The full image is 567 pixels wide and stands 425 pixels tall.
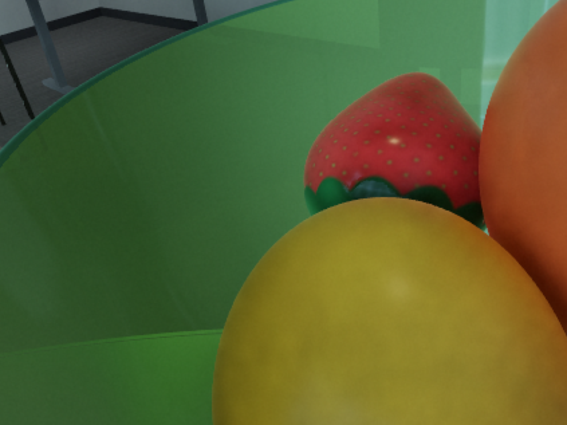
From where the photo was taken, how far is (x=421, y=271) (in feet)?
0.238

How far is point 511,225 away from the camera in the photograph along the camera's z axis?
0.088m

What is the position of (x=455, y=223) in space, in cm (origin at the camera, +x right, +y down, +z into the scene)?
(2.6, 0.1, 8.2)

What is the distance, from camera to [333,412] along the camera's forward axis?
6.8 centimetres

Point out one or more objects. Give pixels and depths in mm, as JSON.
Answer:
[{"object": "yellow fruit", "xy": [426, 393], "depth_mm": 65}]

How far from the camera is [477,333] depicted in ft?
0.223

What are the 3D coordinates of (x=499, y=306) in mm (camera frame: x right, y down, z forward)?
(28, 12, 71)

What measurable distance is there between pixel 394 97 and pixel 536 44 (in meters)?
0.038

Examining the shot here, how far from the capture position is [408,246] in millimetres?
76

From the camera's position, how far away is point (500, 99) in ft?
0.298

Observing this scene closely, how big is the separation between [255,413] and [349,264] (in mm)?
24

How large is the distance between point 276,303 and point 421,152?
0.047 m

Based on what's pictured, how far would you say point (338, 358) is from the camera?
70 millimetres

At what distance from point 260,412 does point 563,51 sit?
0.066 m

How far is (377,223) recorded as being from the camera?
8.0 cm
